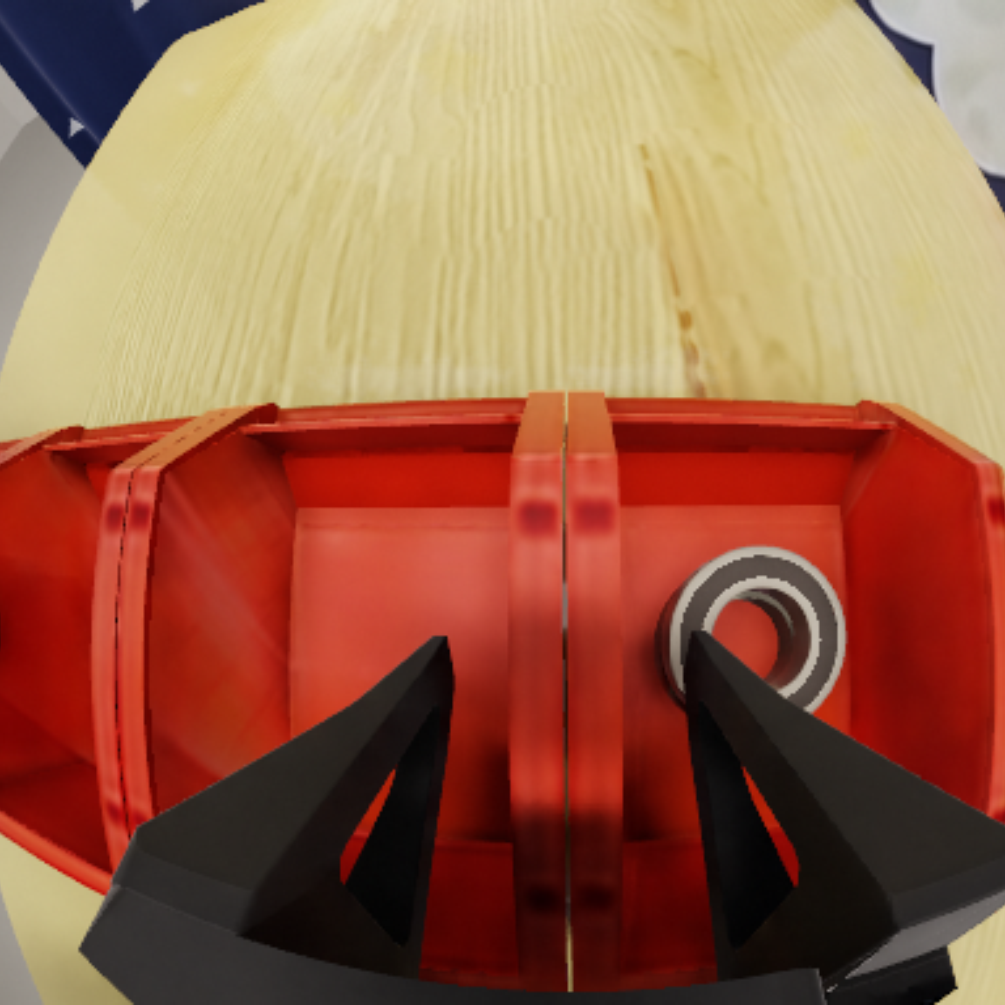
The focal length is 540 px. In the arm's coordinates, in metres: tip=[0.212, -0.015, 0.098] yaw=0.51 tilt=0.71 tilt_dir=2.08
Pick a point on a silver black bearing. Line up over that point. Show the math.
Silver black bearing: pixel (823, 647)
Where the gripper would land: (569, 646)
Gap right in the picture ≈ 0.073 m
Gap up in the picture ≈ -0.002 m
Picture right, in the arm's axes = (cos(yaw), sin(yaw)) = (cos(0.51), sin(0.51)) = (0.873, 0.488)
Picture up, in the arm's axes = (-sin(yaw), cos(yaw)) = (-0.488, 0.873)
Move = gap right · picture right + gap up · picture up = 0.073 · (0.873, 0.488) + (-0.002) · (-0.488, 0.873) = (0.065, 0.034) m
New position = tip + move = (0.212, -0.015) + (0.065, 0.034) = (0.277, 0.019) m
Length of the move = √(0.065² + 0.034²) = 0.073 m
Lined up before moving (within 0.02 m)? 0.073 ≥ 0.02, so no
